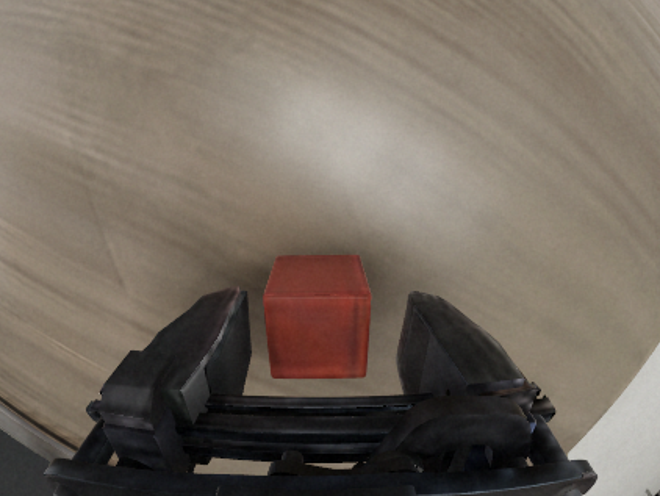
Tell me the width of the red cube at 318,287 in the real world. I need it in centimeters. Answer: 2.9 centimeters
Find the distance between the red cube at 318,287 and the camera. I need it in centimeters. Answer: 9.6 centimeters
